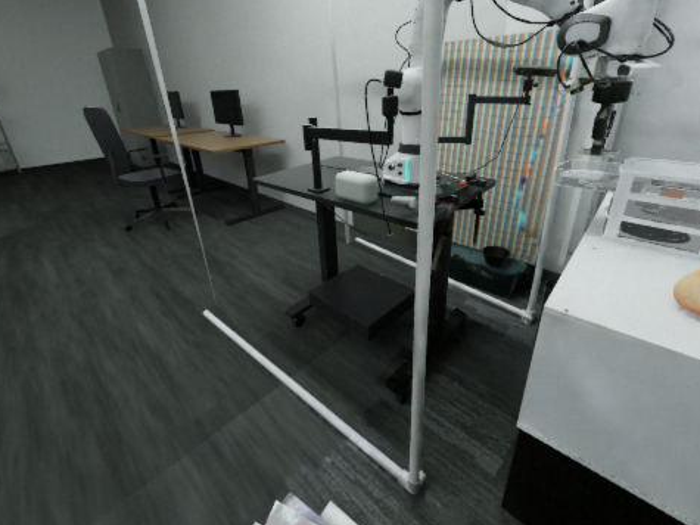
Can you tell how far the point at column 568, row 34 is from the camera?
703 mm
Estimate how far the point at column 568, row 34 lies from the white rounded box @ column 354, row 189 in the physical scene.
711 mm
Depth estimate for the white rounded box @ column 354, row 189, please.
1123 mm
The point at column 506, row 366 vs the point at column 383, row 272: is the first one nearer the camera?
yes
Report the depth value at the point at column 538, row 0.
771 mm
For this photo, is the point at column 71, row 477 or the point at column 677, row 164 closer to the camera?
the point at column 677, row 164
